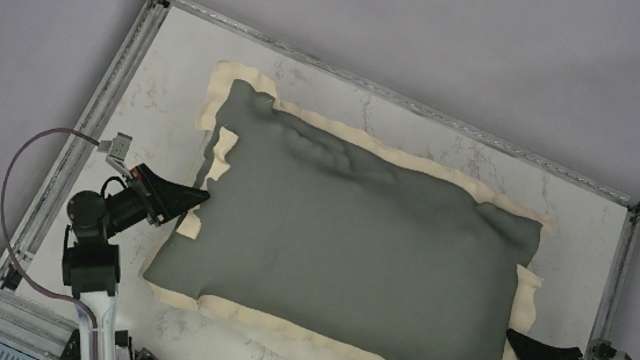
So how far away from us is the surface at (47, 251) in this picture?
Options: 8.16m | 3.73m | 1.70m | 17.85m
-> 1.70m
If I drew a straight line from the surface at (73, 312) to the grey pillowcase at (352, 278), how long would it be?
Options: 0.60m | 0.32m
-> 0.60m
Would you say the surface at (409, 325) or the surface at (73, 312) is farther from the camera?
Options: the surface at (73, 312) | the surface at (409, 325)
-> the surface at (73, 312)
Of the grey pillowcase at (352, 278) and the surface at (158, 114), which sits deeper in the scene?
Options: the surface at (158, 114) | the grey pillowcase at (352, 278)
-> the surface at (158, 114)
Distance from the surface at (47, 251) to the surface at (386, 290)?
Options: 0.10m | 0.71m | 0.19m | 0.37m
-> 0.71m
From where this photo was taken, how far away is the surface at (425, 251)?
Options: 1.44m | 0.93m
-> 1.44m
Has the surface at (85, 323) got more than 0.9m of space between it and the camera?
Options: No | Yes
-> Yes
